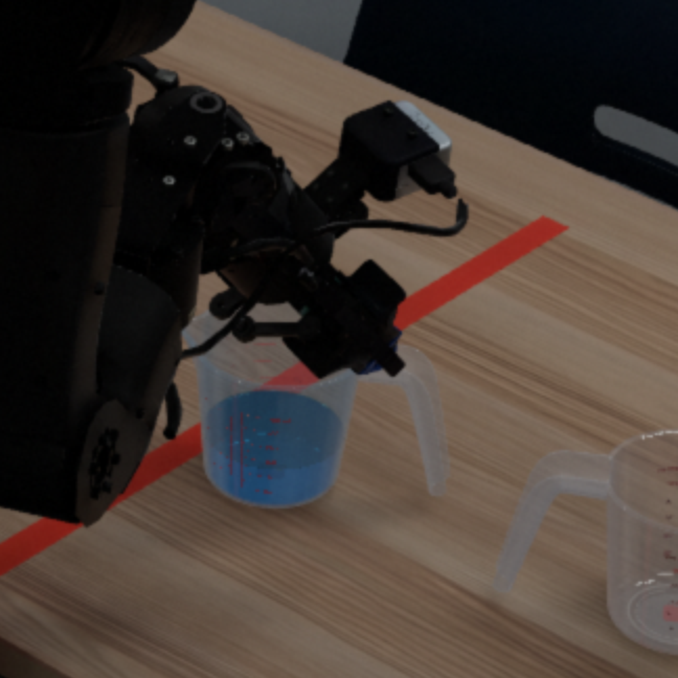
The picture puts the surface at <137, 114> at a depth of 1.88 metres.
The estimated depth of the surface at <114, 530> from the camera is 2.10 metres.
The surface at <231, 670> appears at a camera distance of 2.00 metres.
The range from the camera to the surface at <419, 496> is 2.14 metres.
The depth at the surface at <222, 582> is 2.06 metres.
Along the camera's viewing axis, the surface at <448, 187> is 1.94 metres out.
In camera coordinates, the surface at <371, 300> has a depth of 1.96 metres.
